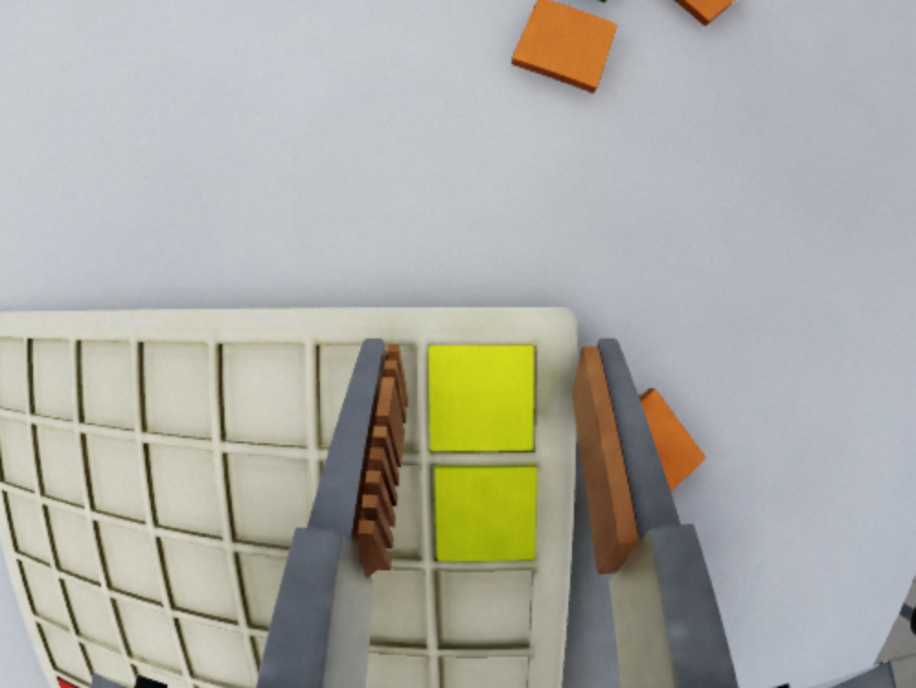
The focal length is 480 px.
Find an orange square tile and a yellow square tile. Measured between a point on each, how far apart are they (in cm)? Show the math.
Orange square tile: pixel (556, 39), depth ≈ 11.9 cm
Yellow square tile: pixel (486, 387), depth ≈ 11.3 cm
Gap across the image ≈ 9.6 cm
Depth gap = 11.9 - 11.3 = 0.6 cm
Distance = sqrt(gap across the image^2 + depth gap^2) = sqrt(9.6^2 + 0.6^2) = 9.6 cm
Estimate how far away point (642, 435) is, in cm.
7.1
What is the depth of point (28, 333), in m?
0.114
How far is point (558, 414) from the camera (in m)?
0.114
